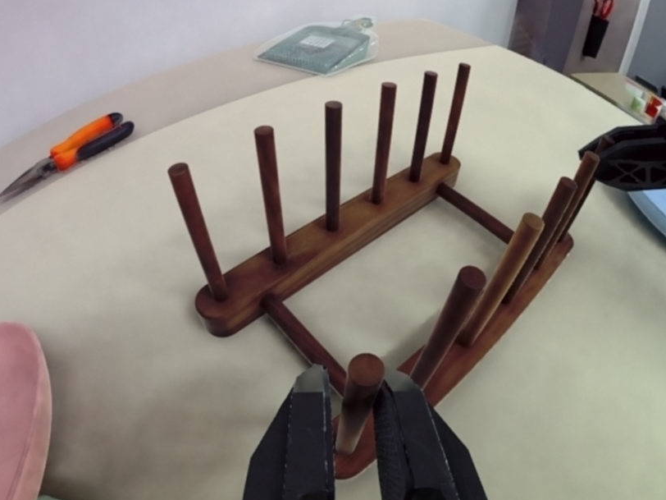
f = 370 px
Q1. what is distance of the wooden dish rack at (522, 271) to the camera
Measure in centimeters.
A1. 16.0 centimeters.

Q2. distance camera the spot at (584, 1)
Measure in centimeters.
A2. 84.8 centimeters.

Q3. How far away from the viewer does the spot at (107, 352) sit, in centimeters?
A3. 17.2 centimeters.

Q4. What's nearer the camera in this picture, the spot at (583, 416) or the spot at (60, 29)?
A4. The spot at (583, 416).

Q5. Depth estimate for the spot at (361, 290), please. Measure in centimeters.
A5. 20.7 centimeters.

Q6. From this vantage point, how far off is the spot at (635, 448), in centimeters?
A6. 13.7 centimeters.

Q7. What distance separates the spot at (249, 401) from the camera, in centimeters?
A7. 16.1 centimeters.

Q8. how far apart the wooden dish rack at (522, 271) and the spot at (635, 448)
Measure in centimeters.
A8. 13.0 centimeters.

